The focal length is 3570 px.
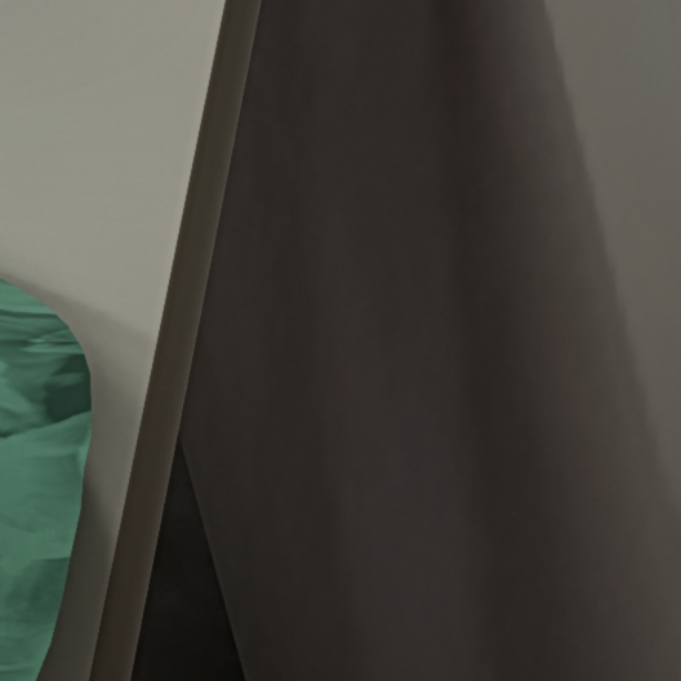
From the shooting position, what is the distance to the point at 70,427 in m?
0.831

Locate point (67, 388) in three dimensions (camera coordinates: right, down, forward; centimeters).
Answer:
(-6.5, 1.1, 84.4)

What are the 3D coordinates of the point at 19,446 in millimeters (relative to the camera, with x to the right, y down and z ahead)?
(-74, 24, 821)

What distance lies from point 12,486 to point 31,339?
0.209ft

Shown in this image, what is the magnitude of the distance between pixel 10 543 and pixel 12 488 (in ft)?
0.055

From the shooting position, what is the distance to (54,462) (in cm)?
81.8

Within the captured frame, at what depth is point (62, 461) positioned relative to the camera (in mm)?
819

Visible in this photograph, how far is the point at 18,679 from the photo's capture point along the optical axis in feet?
2.525

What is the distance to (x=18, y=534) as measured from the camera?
0.798m

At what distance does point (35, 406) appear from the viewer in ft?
2.743

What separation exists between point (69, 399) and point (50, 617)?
7.4 centimetres

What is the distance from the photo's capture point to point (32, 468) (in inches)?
32.06

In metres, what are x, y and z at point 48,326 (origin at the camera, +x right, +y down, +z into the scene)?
(-0.071, -0.003, 0.870)

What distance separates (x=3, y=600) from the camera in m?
0.783

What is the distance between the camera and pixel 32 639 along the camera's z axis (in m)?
0.778
